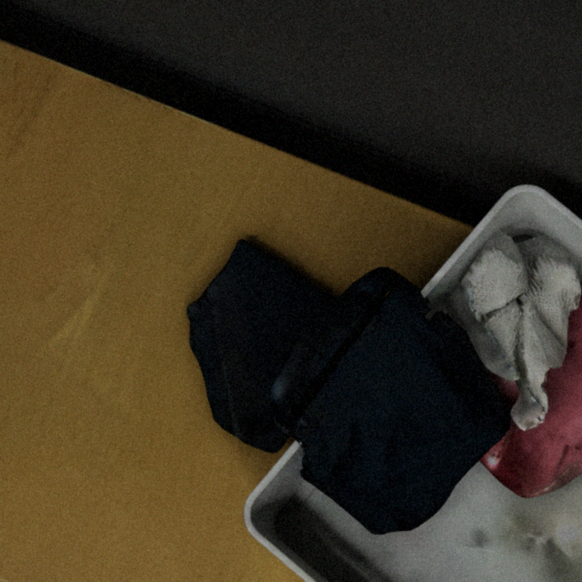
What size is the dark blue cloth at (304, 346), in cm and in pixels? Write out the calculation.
Physical size ~ 29.3 cm
Edge pixels: (213, 278), (469, 470)
Size in the image = sqrt((469 - 213)**2 + (470 - 278)**2) = 320 px
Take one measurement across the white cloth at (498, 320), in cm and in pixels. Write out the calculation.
Physical size ~ 11.2 cm
Edge pixels: (445, 303), (567, 343)
Size in the image = sqrt((567 - 445)**2 + (343 - 303)**2) = 128 px
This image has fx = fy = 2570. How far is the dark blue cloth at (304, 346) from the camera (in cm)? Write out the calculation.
Distance from the camera = focal length * physical size / size in the image = 2570 * 29.3 / 320 = 235.3 cm
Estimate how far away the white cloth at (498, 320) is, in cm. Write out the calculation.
Distance from the camera = focal length * physical size / size in the image = 2570 * 11.2 / 128 = 224.9 cm
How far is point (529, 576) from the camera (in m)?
2.280
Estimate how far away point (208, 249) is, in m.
2.334
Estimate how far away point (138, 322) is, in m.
2.323
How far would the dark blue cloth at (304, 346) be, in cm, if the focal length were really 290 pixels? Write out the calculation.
Distance from the camera = focal length * physical size / size in the image = 290 * 29.3 / 320 = 26.6 cm
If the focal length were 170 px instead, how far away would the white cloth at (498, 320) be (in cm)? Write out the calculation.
Distance from the camera = focal length * physical size / size in the image = 170 * 11.2 / 128 = 14.9 cm
